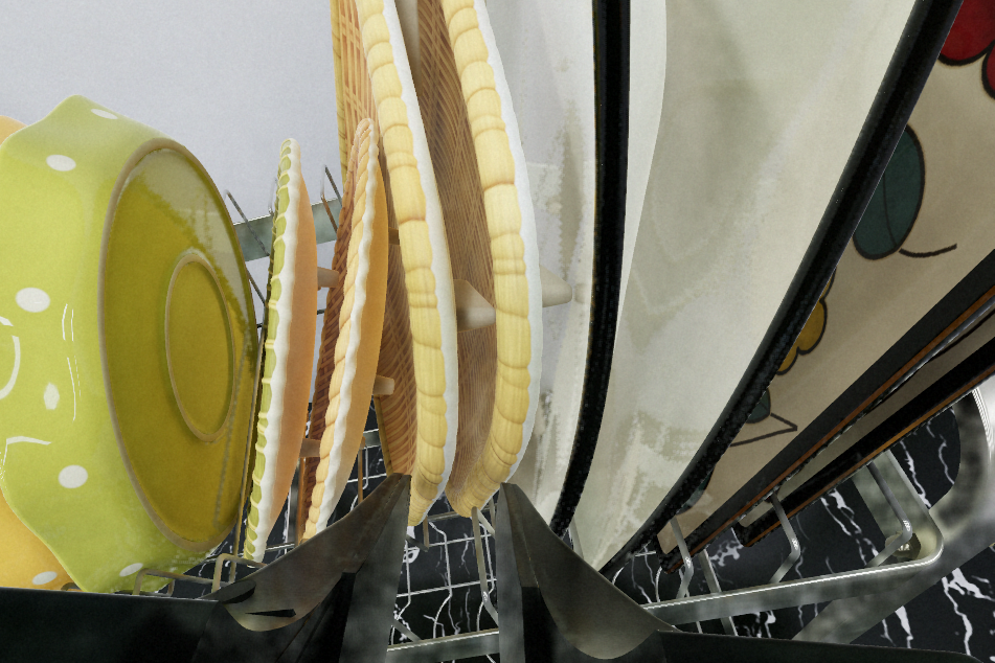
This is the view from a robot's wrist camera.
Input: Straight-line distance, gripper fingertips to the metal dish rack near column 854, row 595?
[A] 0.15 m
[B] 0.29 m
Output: A
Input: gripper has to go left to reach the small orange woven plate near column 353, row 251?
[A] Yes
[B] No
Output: A
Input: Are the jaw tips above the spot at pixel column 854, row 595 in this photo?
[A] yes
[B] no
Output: A
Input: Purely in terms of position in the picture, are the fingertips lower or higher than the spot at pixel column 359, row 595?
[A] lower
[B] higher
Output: B
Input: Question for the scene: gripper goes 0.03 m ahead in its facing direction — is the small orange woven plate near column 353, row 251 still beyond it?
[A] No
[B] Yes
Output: B
